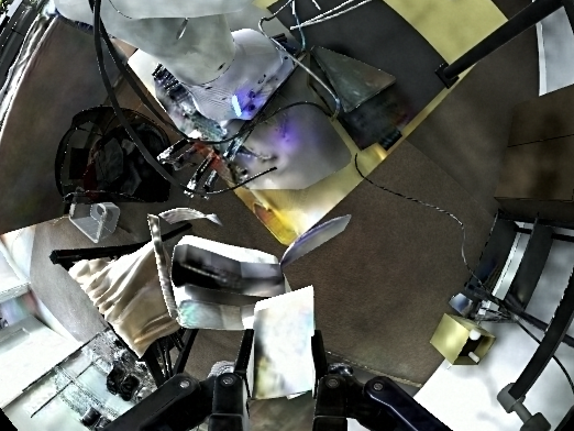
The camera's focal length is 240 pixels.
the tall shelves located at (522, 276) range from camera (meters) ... 0.896
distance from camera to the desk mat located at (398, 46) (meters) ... 0.475
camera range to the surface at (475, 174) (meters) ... 1.242
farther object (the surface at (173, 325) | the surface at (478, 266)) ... surface at (478, 266)
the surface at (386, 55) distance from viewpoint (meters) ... 0.479
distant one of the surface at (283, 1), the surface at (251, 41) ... surface at (283, 1)
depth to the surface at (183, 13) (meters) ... 0.138
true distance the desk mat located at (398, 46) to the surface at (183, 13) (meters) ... 0.568
